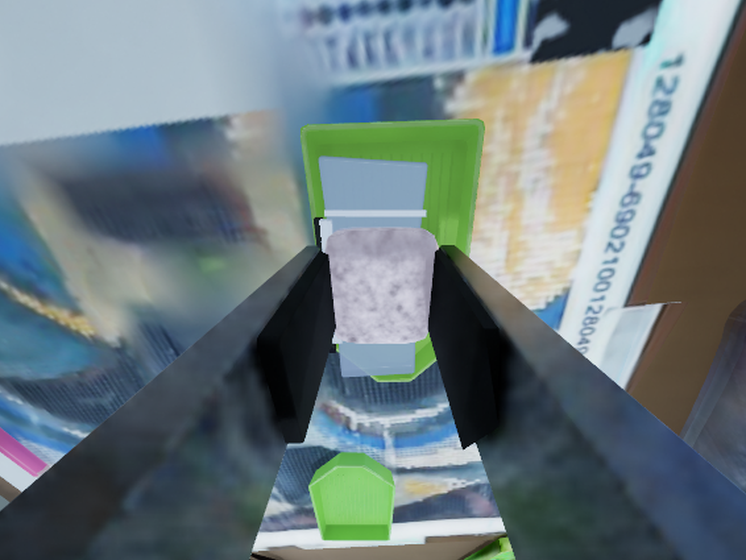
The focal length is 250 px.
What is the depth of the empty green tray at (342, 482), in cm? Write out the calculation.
Actual size ≈ 5.0 cm
Edges: (311, 496), (394, 496)
Apparent size = 394 − 311 = 83 px
Depth = focal length × actual size / apparent size = 250 × 5.0 / 83 = 15.1 cm
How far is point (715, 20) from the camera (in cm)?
6.3
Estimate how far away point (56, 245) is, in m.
0.089
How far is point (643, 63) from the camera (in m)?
0.067
